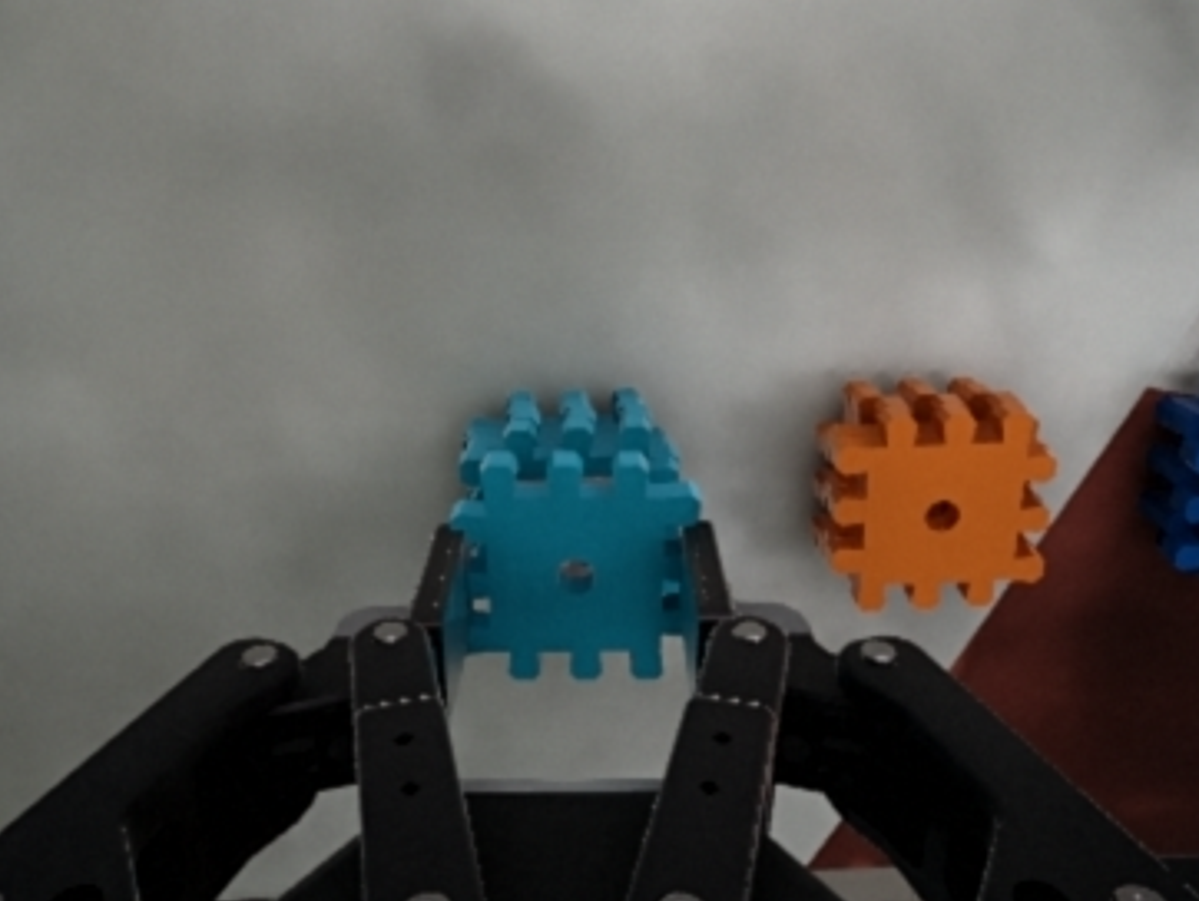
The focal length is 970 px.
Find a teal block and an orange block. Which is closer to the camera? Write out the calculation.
Teal block: at (554, 525), depth ≈ 18.6 cm
Orange block: at (895, 475), depth ≈ 21.2 cm
Depths: 18.6 < 21.2
Closer: teal block
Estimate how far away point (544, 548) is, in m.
0.19
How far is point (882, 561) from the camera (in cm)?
22.0
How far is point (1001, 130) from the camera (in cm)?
21.2
